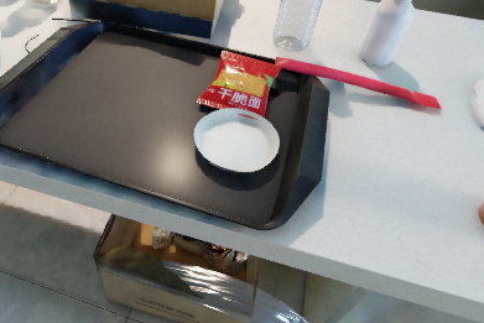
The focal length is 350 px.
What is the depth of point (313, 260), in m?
0.360
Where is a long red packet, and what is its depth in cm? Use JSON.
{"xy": [352, 81], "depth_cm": 51.9}
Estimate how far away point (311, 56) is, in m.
0.606
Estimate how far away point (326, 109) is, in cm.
46.2
